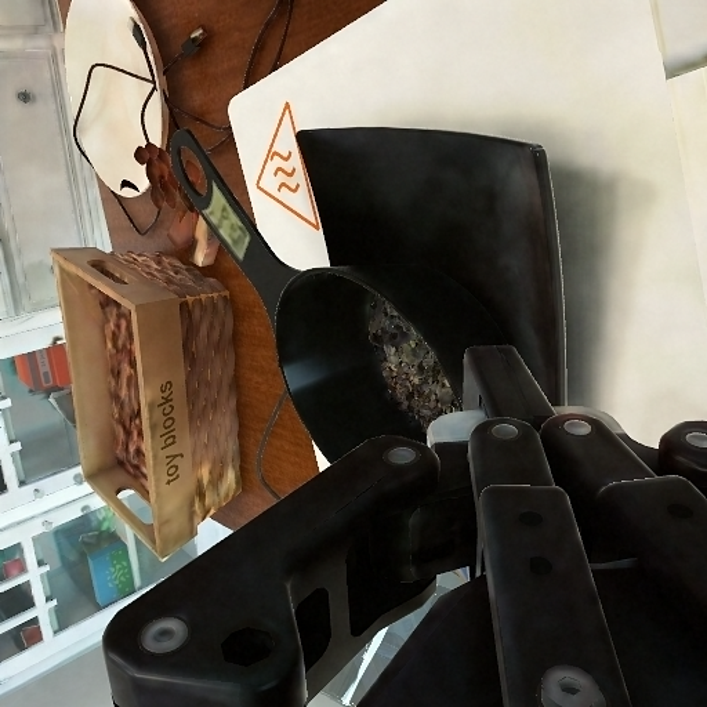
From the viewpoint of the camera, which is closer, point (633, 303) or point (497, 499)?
point (497, 499)

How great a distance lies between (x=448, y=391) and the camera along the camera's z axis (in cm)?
24.7

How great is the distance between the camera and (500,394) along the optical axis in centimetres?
14.3

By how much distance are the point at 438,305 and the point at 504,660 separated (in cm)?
15.7

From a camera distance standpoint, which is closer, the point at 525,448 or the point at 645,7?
the point at 525,448

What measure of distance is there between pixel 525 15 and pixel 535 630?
0.637 ft

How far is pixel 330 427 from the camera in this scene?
0.906 feet

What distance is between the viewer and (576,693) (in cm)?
7.0

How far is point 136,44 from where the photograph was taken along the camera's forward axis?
2.549 ft

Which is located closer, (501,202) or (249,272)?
(501,202)

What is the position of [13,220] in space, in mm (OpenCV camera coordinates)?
(-870, -341, 1907)

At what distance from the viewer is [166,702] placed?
81 millimetres

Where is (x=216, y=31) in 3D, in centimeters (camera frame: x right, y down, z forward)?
(-12.4, -29.2, 67.5)

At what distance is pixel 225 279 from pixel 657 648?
0.73 metres

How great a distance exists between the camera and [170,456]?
77.9cm

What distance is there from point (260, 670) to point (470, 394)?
9.3 centimetres

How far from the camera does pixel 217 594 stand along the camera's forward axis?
3.57 inches

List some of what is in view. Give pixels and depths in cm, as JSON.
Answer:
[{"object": "black pan", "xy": [323, 399], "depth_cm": 27.8}, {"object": "wooden box", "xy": [181, 315], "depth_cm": 73.5}]
